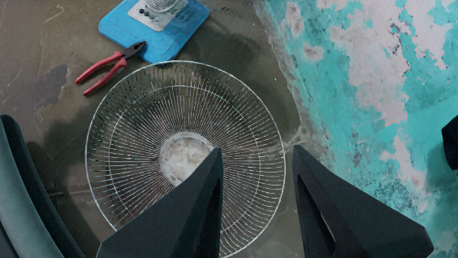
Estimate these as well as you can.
By how much, and which way, is the spot at [114, 190] off to the side of the gripper (inches)? Just the number. Use signs: + is right.
=> -10.7
Lateral shift needed to align the end effector with the spot at [162, 120] (inches)? Just the number. Use signs: + is right.
=> -7.5
Which direction along the image's vertical axis must the gripper shift to point at the spot at [114, 190]?
=> down
